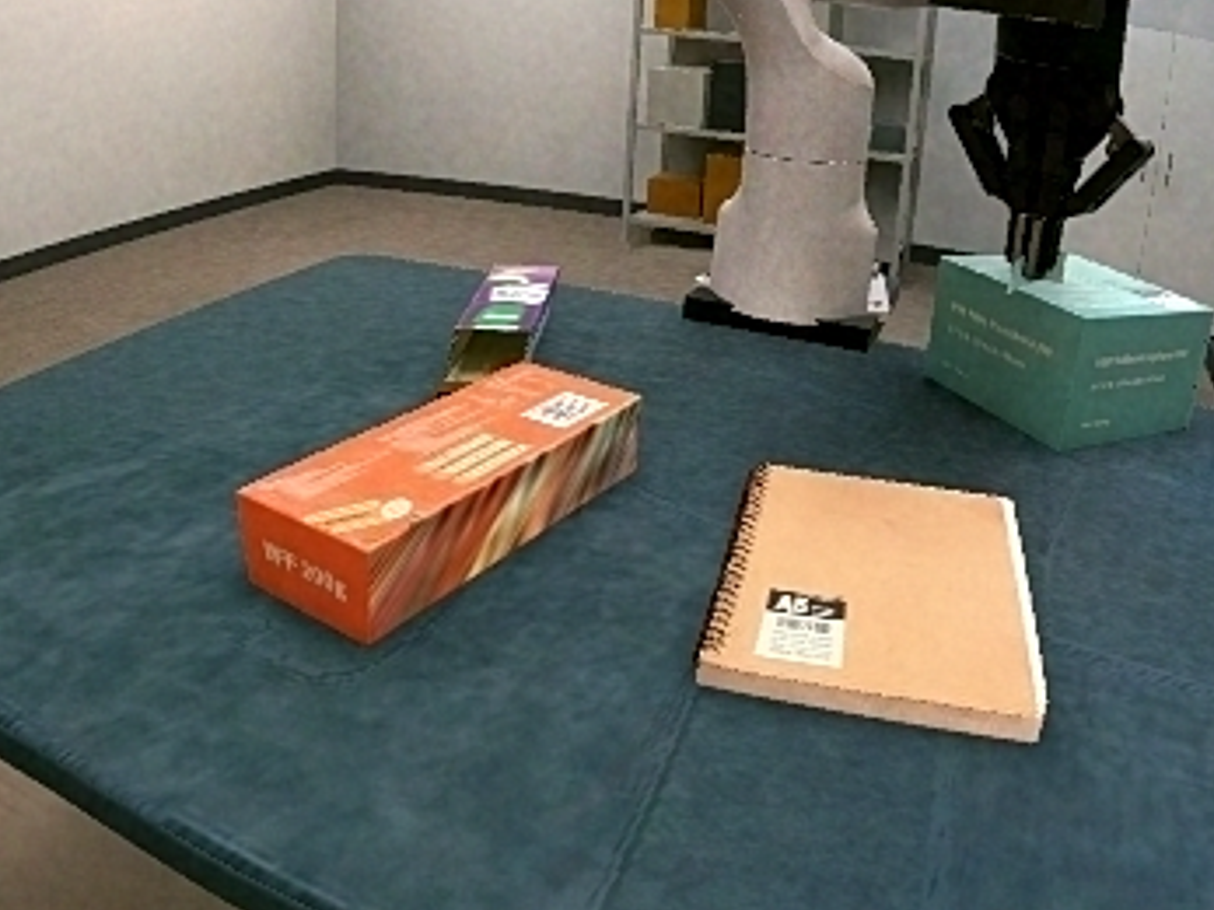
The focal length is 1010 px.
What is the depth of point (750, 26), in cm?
79.9
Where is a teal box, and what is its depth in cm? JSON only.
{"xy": [988, 341], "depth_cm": 73.0}
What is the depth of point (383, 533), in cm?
42.6
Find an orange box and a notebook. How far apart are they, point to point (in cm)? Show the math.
Orange box: at (467, 491), depth ≈ 46.8 cm
Notebook: at (827, 603), depth ≈ 46.5 cm
Gap in the image plane ≈ 17.8 cm
Depth gap = 46.8 - 46.5 = 0.3 cm
Total distance = √(gap in the image plane² + depth gap²) = √(17.8² + 0.3²) = 17.8 cm
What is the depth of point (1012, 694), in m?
0.402
